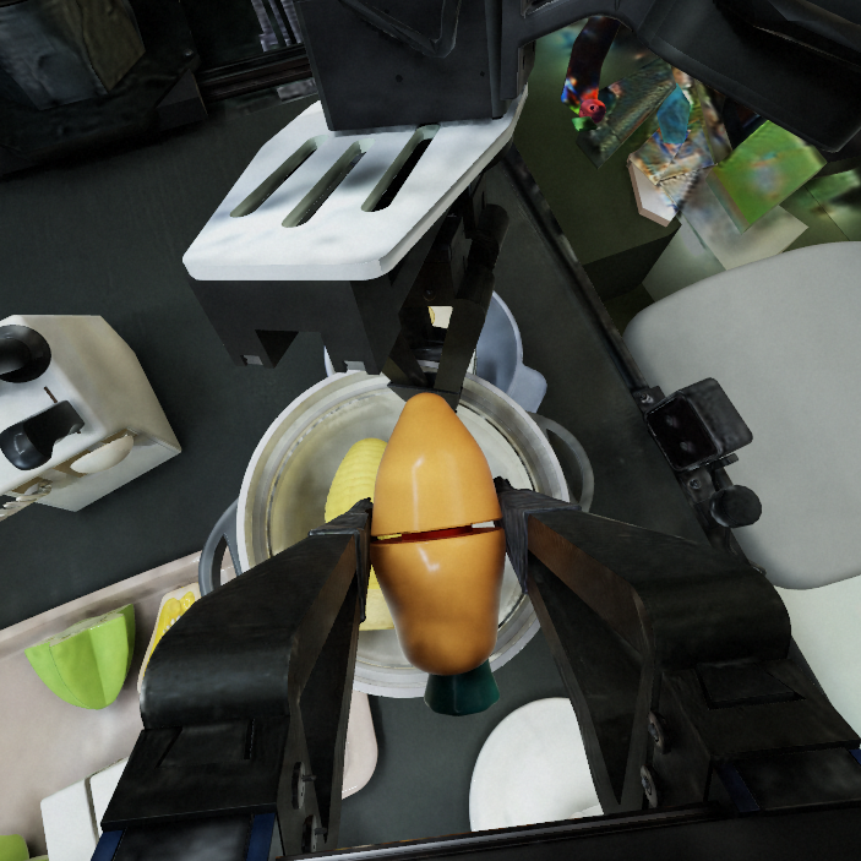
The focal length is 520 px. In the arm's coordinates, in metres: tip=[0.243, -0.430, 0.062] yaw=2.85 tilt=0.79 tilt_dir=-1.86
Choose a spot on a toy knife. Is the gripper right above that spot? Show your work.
Toy knife: pixel (27, 453)
Where the gripper would land: (433, 509)
Offset right in the image ≈ -0.143 m
Offset up in the image ≈ 0.036 m
Image right, in the arm's axes = (cos(yaw), sin(yaw)) = (cos(2.85), sin(2.85)) = (-0.958, 0.287)
Image up, in the arm's axes = (-sin(yaw), cos(yaw)) = (-0.287, -0.958)
Move = offset right × image right + offset up × image up = -0.143 × (-0.958, 0.287) + 0.036 × (-0.287, -0.958) = (0.127, -0.076) m
New position = tip + move = (0.243, -0.430) + (0.127, -0.076) = (0.370, -0.506) m
Length of the move = √(0.127² + (-0.076)²) = 0.148 m
Lined up (within 0.02 m)? 0.148 ≥ 0.02, so no
